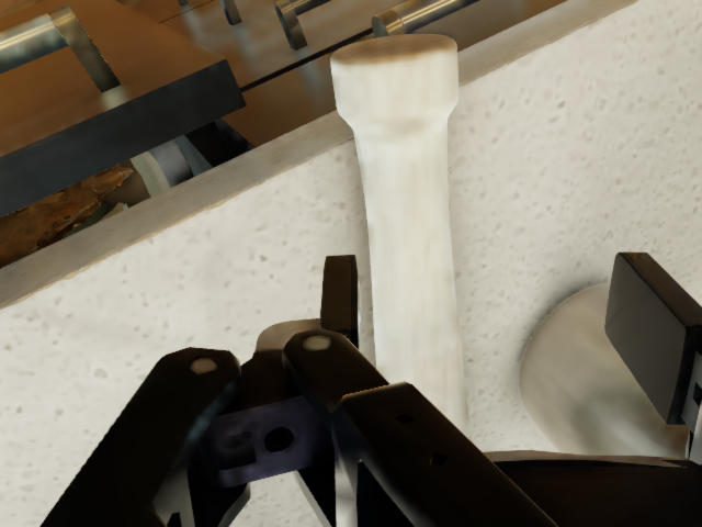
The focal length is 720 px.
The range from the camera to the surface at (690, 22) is 298mm.
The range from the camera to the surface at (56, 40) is 275mm.
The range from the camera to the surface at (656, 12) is 289mm.
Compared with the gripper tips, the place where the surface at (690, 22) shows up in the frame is higher.
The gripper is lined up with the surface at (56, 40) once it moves 141mm to the left and 41mm up.
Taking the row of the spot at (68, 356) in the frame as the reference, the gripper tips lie above it.
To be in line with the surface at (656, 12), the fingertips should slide 94mm to the right.
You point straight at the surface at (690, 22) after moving 111mm to the right and 44mm up.
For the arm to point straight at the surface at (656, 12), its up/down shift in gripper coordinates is 49mm up.
